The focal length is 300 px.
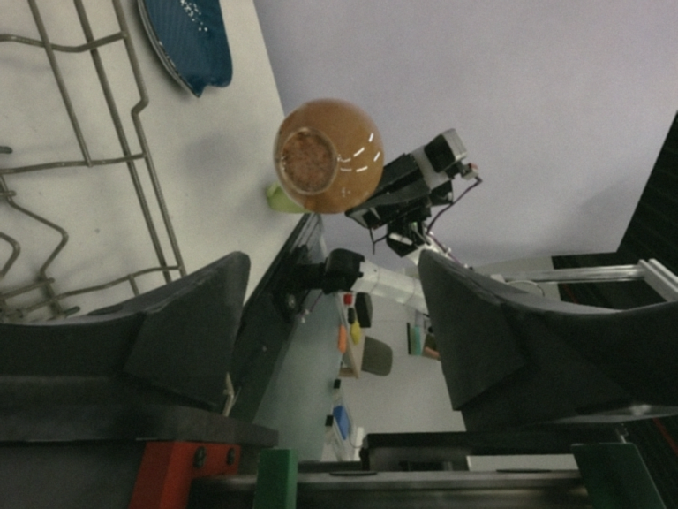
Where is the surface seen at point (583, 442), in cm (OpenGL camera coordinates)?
(5.7, -4.3, -6.9)

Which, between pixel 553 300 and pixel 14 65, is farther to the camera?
pixel 14 65

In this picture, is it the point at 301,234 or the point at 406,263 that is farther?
the point at 406,263

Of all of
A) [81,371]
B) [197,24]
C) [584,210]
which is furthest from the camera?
[584,210]

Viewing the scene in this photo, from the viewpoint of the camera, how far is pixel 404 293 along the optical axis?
2.143 ft

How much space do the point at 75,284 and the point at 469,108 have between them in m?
0.806

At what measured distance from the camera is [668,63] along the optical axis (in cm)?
60.6

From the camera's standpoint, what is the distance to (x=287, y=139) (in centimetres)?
29.9

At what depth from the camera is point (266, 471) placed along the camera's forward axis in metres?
0.027

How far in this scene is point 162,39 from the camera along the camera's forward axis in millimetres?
376

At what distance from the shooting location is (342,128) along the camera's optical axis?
0.291 meters

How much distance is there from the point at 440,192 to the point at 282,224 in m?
0.370

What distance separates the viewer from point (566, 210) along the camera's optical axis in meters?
0.811

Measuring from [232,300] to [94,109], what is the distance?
11.91 inches

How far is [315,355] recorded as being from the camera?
0.830 m

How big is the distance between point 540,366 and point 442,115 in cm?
79.0

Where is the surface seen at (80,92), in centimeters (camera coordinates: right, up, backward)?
(-24.7, 15.5, -28.3)
